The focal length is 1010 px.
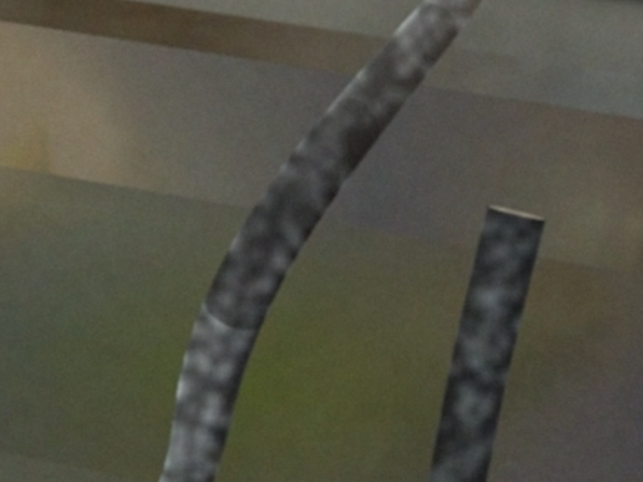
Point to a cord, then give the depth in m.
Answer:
(221, 363), 0.146 m

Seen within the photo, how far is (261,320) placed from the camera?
14.4 cm

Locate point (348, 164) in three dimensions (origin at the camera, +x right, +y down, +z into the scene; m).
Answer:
(0.004, -0.011, 0.150)

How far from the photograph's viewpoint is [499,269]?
8.4cm

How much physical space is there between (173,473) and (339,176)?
0.063 m

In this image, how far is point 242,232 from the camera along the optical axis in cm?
14.3

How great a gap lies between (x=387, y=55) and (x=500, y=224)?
8.7 centimetres

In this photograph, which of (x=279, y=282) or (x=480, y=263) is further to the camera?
(x=279, y=282)

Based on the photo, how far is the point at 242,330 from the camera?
0.469 ft

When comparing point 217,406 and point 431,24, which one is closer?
point 217,406

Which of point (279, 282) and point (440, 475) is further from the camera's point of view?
point (279, 282)

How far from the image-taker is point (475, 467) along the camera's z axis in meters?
0.086

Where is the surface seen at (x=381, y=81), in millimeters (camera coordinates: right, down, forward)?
(9, -25, 159)

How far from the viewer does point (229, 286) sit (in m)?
0.142

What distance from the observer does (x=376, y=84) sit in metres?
0.158

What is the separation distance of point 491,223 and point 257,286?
2.43 inches

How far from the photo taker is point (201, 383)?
0.490 ft
